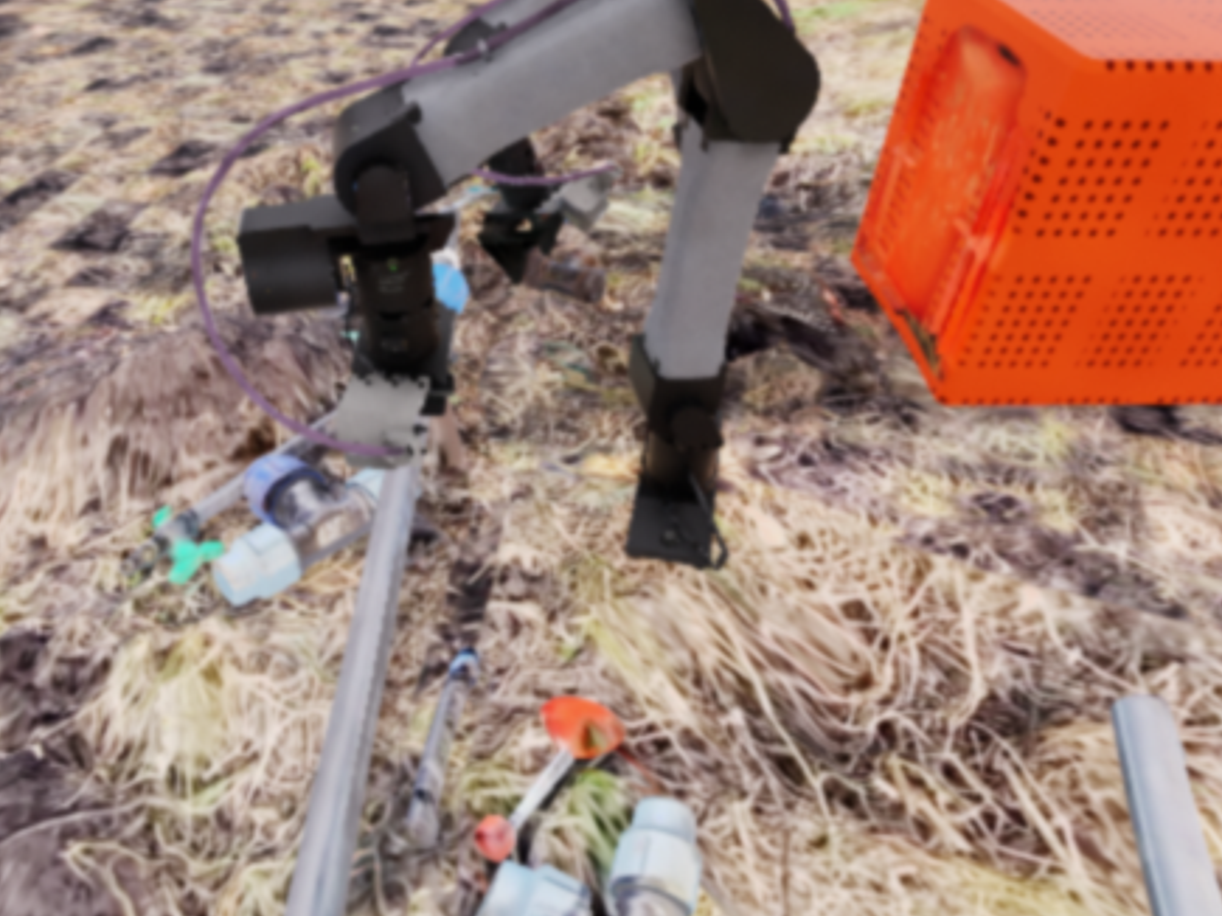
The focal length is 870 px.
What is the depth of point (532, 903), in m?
0.492
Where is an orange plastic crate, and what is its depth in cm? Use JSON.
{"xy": [1136, 139], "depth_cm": 73.9}
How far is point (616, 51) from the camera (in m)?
0.530
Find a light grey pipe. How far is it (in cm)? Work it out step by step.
Pixel: (1164, 790)
Opposite edges: (1140, 864), (1207, 846)
Size in pixels = √((1207 - 1140)² + (864 - 846)²) = 69 px
Real size ≈ 4.0 cm
Distance from the camera = focal length · real size / size in pixels = 870 · 4.0 / 69 = 50.4 cm
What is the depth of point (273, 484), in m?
0.747
